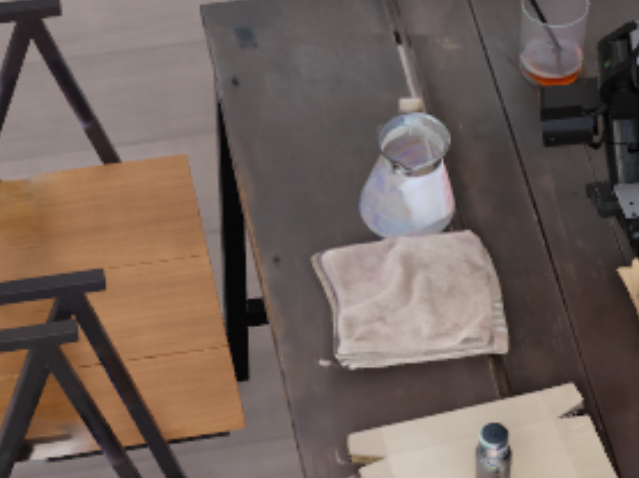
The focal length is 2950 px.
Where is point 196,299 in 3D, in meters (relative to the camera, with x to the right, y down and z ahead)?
(-0.155, 0.077, 3.742)

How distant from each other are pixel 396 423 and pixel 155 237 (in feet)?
2.112

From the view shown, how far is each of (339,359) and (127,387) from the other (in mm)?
295

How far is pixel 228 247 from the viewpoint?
396.7 centimetres

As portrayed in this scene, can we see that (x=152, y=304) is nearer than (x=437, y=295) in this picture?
No

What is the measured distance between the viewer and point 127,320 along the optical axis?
3.720 metres

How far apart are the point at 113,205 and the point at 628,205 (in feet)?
2.610

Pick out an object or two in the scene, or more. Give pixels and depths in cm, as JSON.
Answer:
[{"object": "glass cup", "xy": [557, 60], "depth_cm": 361.2}]

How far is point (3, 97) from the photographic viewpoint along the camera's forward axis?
3.778 metres

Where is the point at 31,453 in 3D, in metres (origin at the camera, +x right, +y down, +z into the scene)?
(-0.349, 0.260, 3.586)

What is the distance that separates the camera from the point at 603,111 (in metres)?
3.346

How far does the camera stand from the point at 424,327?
3378 mm

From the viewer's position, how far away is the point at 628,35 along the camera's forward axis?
10.939ft

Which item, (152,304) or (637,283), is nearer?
(637,283)

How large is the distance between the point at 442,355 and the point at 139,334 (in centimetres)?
50.1

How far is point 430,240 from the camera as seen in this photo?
3.463 m

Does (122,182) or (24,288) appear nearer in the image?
(24,288)

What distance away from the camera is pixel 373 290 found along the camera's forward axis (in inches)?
134.47
